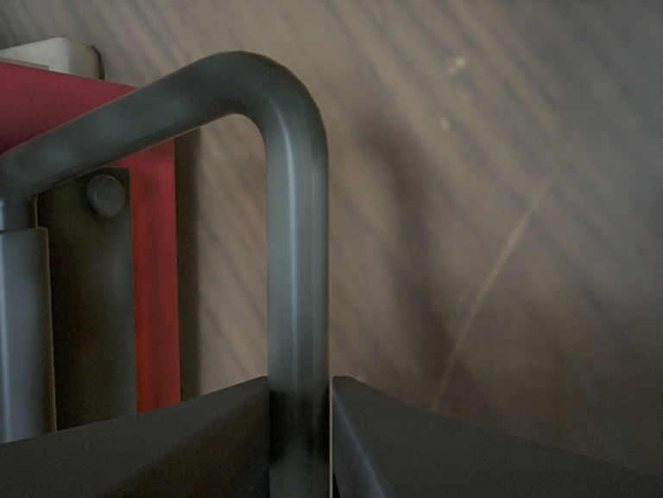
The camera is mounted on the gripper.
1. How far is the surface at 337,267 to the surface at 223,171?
About 3.7 cm
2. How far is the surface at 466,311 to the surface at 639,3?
About 5.7 cm
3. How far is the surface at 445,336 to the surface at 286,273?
About 5.3 cm
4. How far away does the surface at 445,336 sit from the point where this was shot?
About 11.5 cm
